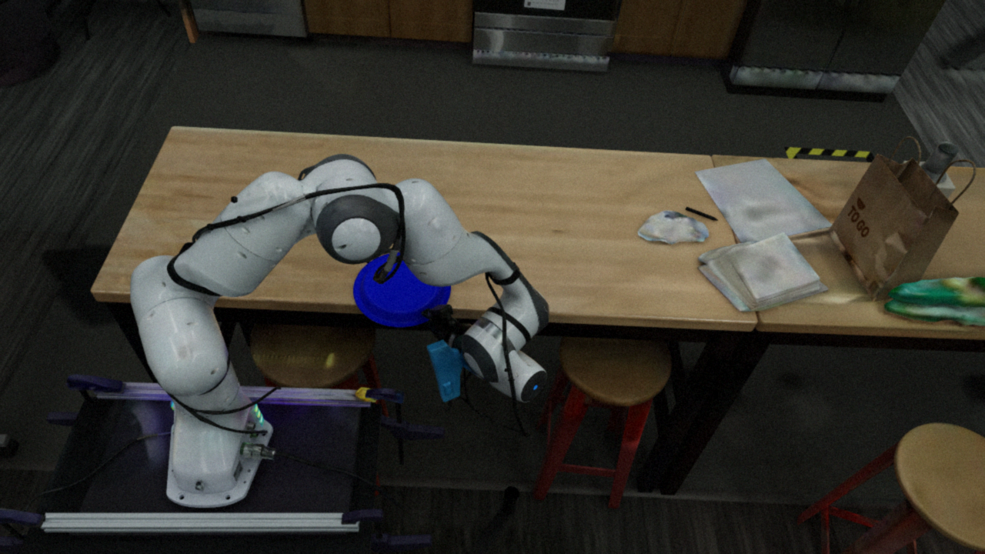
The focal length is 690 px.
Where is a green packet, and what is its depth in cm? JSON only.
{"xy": [917, 291], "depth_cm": 157.8}
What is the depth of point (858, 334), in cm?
163.1
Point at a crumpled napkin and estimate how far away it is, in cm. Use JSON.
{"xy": [675, 225], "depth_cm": 173.1}
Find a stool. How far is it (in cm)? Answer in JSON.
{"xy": [946, 495], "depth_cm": 169.4}
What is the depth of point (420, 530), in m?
2.244
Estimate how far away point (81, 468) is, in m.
1.302
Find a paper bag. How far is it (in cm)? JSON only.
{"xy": [873, 218], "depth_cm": 162.9}
